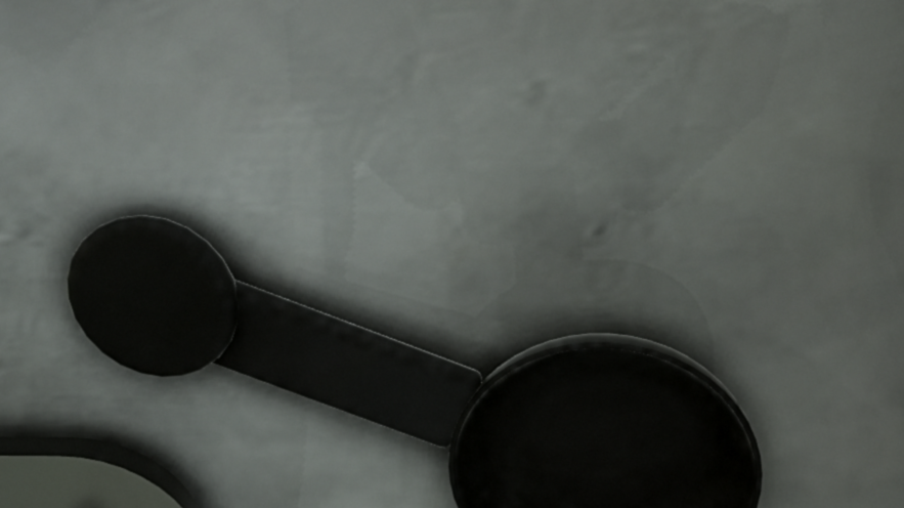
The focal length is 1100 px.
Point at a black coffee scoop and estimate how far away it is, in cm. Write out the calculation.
Position in the image: (684, 433)
Edges: (85, 334), (758, 503)
Size in pixels = √((758 − 85)² + (503 − 334)²) = 694 px
Physical size ≈ 11.7 cm
Depth = focal length × physical size ÷ size in pixels = 1100 × 11.7 ÷ 694 = 18.5 cm
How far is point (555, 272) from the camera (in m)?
0.18
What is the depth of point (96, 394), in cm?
19.7
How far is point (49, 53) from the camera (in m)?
0.16
